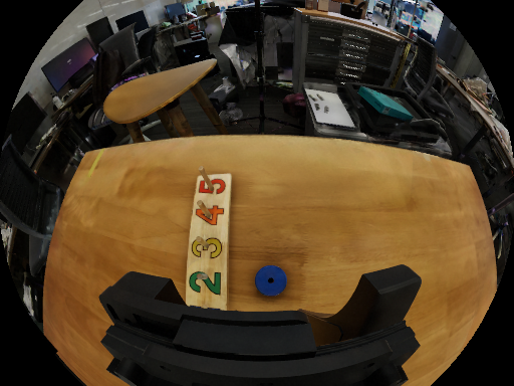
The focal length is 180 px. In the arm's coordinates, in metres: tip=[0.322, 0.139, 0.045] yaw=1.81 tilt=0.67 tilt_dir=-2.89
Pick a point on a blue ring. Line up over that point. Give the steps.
Blue ring: at (280, 286)
Spot straight below the gripper: (268, 304)
Gap right in the image ≈ 0.015 m
Gap up in the image ≈ 0.023 m
Image right, in the arm's axes = (cos(yaw), sin(yaw)) = (cos(1.81), sin(1.81)) = (-0.237, 0.972)
Image up, in the arm's axes = (-sin(yaw), cos(yaw)) = (-0.972, -0.237)
Move = gap right × image right + gap up × image up = 0.015 × (-0.237, 0.972) + 0.023 × (-0.972, -0.237) = (-0.026, 0.009) m
Target = tip + move = (0.322, 0.139) + (-0.026, 0.009) = (0.296, 0.148) m
Distance to move = √((-0.026)² + 0.009²) = 0.028 m
Lined up before the move (within 0.02 m)? 0.028 ≥ 0.02, so no
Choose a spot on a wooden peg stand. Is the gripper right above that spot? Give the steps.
Wooden peg stand: at (214, 208)
Spot straight below the gripper: (268, 304)
Gap right in the image ≈ -0.071 m
Gap up in the image ≈ 0.126 m
Image right, in the arm's axes = (cos(yaw), sin(yaw)) = (cos(1.81), sin(1.81)) = (-0.237, 0.972)
Image up, in the arm's axes = (-sin(yaw), cos(yaw)) = (-0.972, -0.237)
Move = gap right × image right + gap up × image up = -0.071 × (-0.237, 0.972) + 0.126 × (-0.972, -0.237) = (-0.106, -0.099) m
Target = tip + move = (0.322, 0.139) + (-0.106, -0.099) = (0.216, 0.040) m
Distance to move = √((-0.106)² + (-0.099)²) = 0.145 m
Lined up (within 0.02 m)? 0.145 ≥ 0.02, so no
